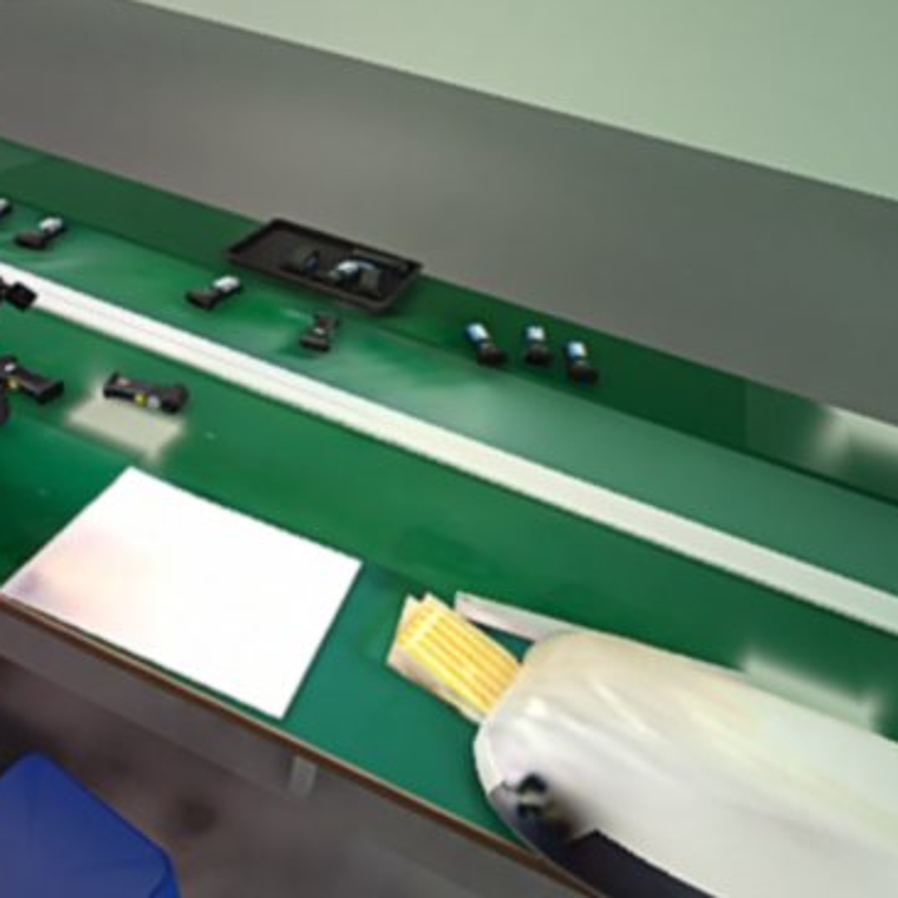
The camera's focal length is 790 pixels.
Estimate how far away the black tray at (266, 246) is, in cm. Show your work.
True size ~ 48.2 cm
Edge pixels: (242, 238), (403, 289)
Size in the image = sqrt((403 - 242)**2 + (289 - 238)**2) = 169 px
Distance = focal length * true size / size in the image = 790 * 48.2 / 169 = 225.3 cm
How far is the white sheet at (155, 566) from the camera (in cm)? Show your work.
True size ~ 43.9 cm
Edge pixels: (66, 526), (321, 641)
Size in the image = sqrt((321 - 66)**2 + (641 - 526)**2) = 280 px
Distance = focal length * true size / size in the image = 790 * 43.9 / 280 = 123.9 cm
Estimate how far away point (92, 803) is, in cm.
113.9
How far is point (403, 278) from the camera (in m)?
2.21
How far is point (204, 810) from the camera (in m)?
1.64
